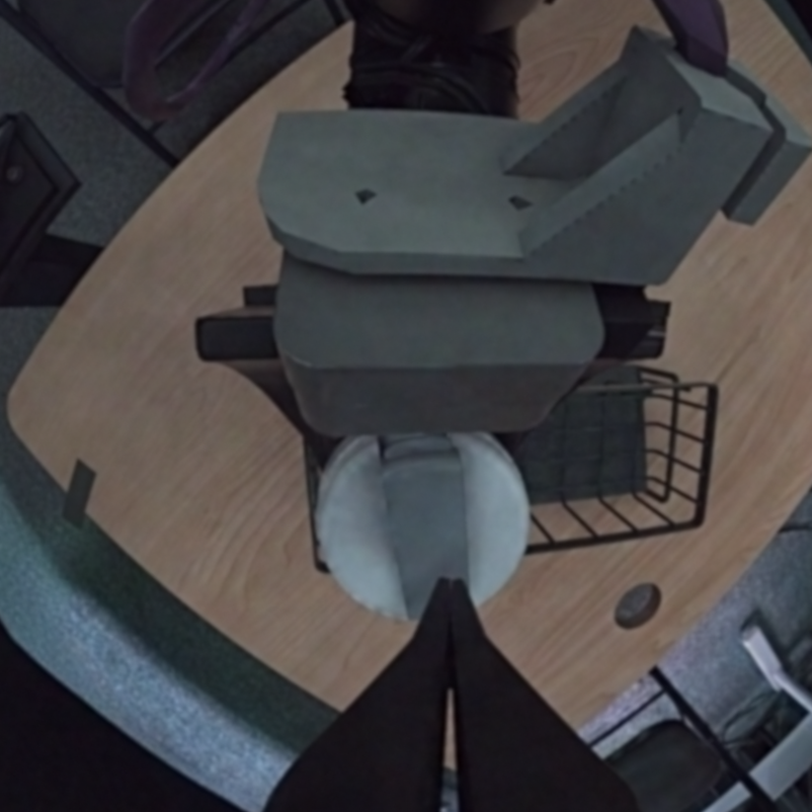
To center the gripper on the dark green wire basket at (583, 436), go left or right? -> Right, as far as I can tell.
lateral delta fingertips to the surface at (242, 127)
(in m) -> Close to 0.142 metres to the left.
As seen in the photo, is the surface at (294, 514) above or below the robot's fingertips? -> In the photo, the surface at (294, 514) is above the robot's fingertips.
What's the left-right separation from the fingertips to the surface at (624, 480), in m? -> Estimate: 0.118 metres to the right.
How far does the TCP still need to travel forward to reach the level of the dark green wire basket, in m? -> It's 0.212 metres.
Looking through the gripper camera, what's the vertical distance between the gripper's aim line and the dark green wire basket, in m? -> Just 0.009 metres up.
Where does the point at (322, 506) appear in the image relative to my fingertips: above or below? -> The point at (322, 506) appears above the fingertips in the image.
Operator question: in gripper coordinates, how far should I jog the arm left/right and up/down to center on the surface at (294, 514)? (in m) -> Move 0.111 metres to the left and 0.046 metres down.
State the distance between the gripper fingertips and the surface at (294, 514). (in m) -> 0.240 metres from the fingertips.
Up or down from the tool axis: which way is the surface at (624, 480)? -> For pointing at the surface at (624, 480), the required vertical shift in gripper coordinates is down.
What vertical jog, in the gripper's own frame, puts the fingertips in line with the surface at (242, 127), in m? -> Jog 0.223 metres up.
